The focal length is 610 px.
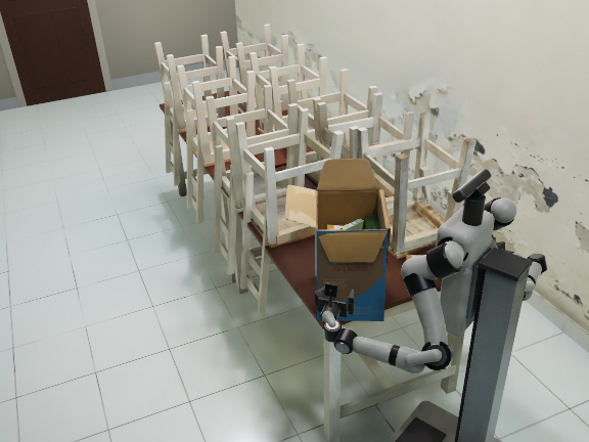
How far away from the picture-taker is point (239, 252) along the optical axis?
360.0 cm

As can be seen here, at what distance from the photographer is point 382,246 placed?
2.206 m

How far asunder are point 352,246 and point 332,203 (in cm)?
30.3

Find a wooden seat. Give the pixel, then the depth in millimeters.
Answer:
[258,212], 2985 millimeters

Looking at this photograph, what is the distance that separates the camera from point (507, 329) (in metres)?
1.977

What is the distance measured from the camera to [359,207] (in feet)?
8.056

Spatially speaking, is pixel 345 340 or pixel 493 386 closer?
pixel 345 340

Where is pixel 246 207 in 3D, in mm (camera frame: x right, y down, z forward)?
(-232, -67, 2988)

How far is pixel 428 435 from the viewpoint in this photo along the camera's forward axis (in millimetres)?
2610

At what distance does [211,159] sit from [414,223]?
4.210 feet

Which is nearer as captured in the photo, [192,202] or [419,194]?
[419,194]

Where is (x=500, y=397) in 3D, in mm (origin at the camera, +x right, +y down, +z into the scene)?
(736, 631, 2221)

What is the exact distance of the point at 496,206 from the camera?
6.500 feet

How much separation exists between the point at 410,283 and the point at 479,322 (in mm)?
317

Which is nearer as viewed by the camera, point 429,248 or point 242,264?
point 429,248

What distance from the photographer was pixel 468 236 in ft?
6.153

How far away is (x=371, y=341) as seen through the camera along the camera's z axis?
1.917 metres

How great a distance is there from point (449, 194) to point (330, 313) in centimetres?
103.3
